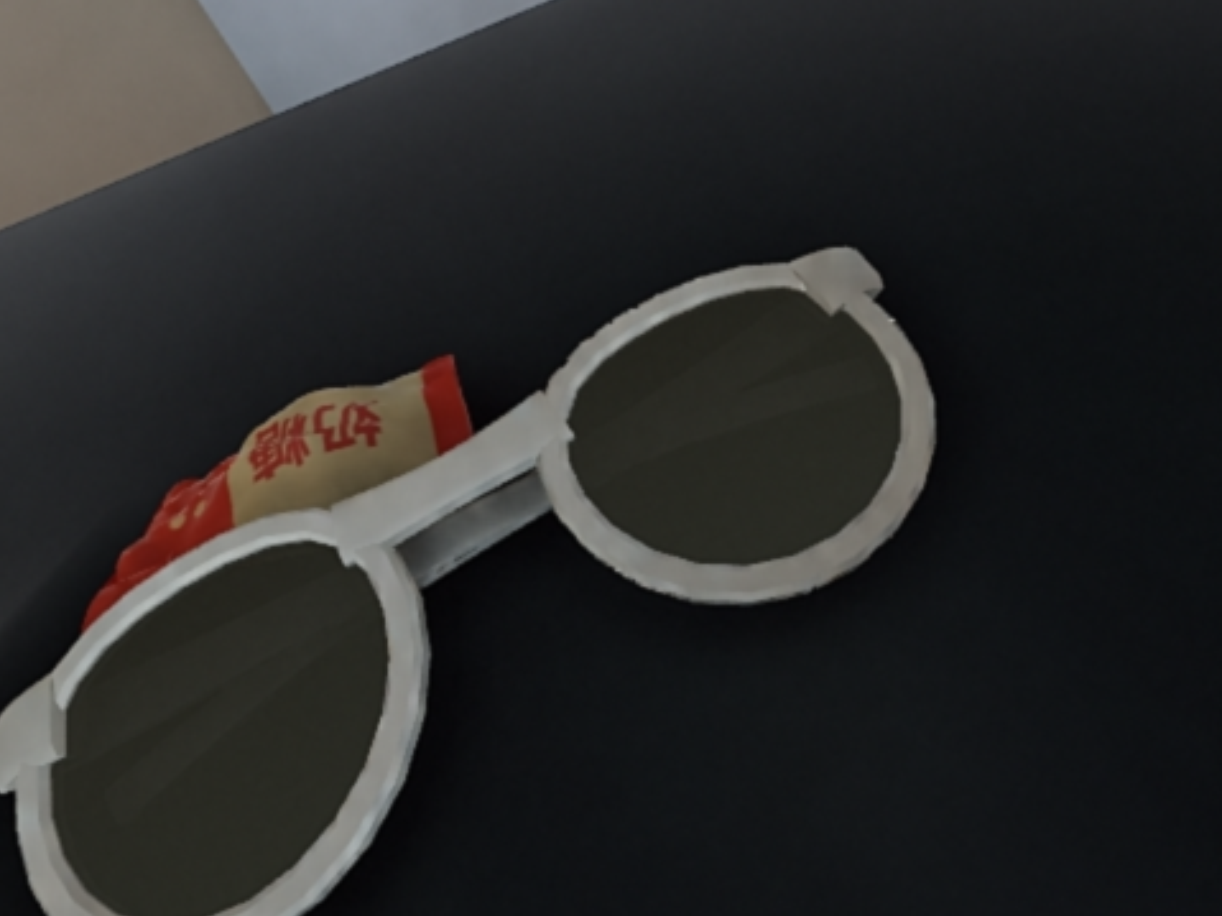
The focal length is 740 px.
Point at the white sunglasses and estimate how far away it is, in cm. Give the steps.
Position in the image: (707, 452)
Edge pixels: (27, 872), (895, 324)
Size in pixels = sqrt((895 - 27)^2 + (872 - 324)^2) = 1027 px
Actual size: about 11.2 cm
Distance from the camera = focal length * actual size / size in pixels = 740 * 11.2 / 1027 = 8.1 cm
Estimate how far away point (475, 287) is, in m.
0.14
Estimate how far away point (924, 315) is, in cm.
10.3
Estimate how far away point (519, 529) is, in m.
0.10
